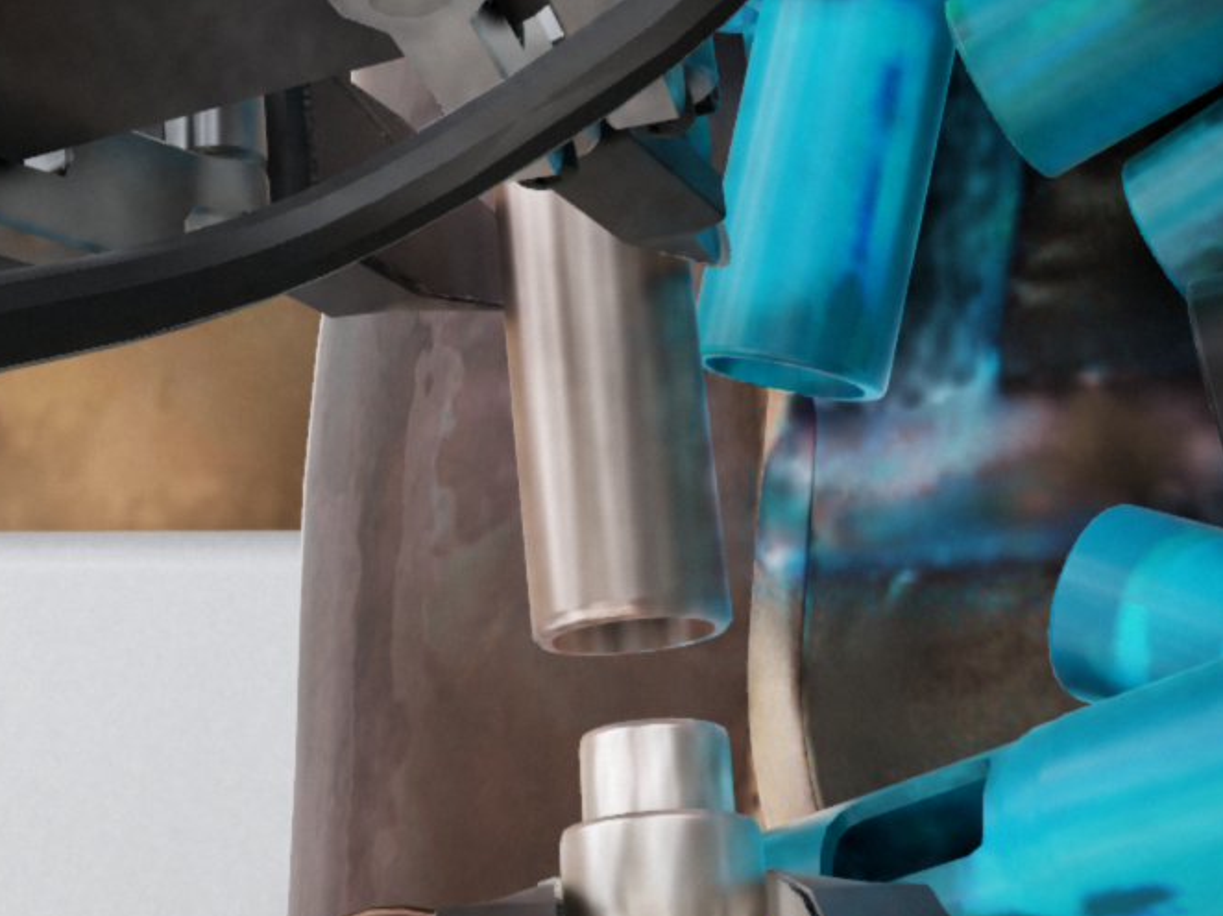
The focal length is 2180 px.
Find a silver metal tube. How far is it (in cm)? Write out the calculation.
Position in the image: (660, 527)
Edge pixels: (513, 422), (707, 405)
Apparent span = √((707 - 513)² + (422 - 405)²) = 195 px
Real span ≈ 2.1 cm
Distance = focal length × real span / apparent span = 2180 × 2.1 / 195 = 23.5 cm
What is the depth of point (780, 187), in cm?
31.1
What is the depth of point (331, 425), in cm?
39.8
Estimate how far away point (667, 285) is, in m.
0.236
